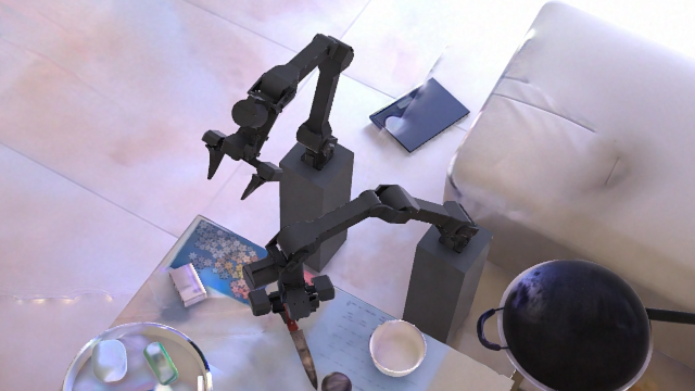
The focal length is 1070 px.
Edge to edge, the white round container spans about 13 cm.
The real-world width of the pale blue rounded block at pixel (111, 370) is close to 7 cm.
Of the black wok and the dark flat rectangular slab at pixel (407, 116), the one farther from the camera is the dark flat rectangular slab.
